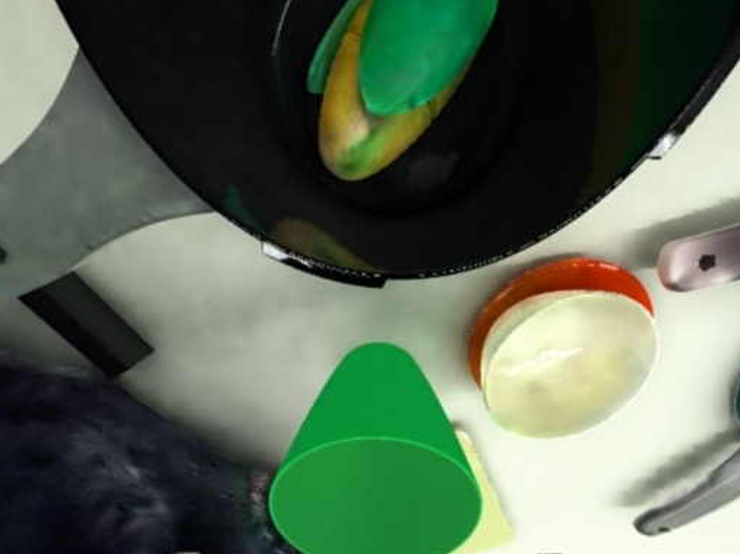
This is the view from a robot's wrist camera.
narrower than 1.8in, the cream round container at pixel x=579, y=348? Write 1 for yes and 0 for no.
0

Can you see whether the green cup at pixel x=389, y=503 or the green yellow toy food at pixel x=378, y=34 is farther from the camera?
The green cup

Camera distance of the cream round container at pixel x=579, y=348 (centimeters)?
Roughly 15.7cm

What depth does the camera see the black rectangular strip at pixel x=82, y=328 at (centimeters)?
Roughly 14.0cm

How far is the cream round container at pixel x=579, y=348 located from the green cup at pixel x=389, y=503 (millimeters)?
Roughly 132mm

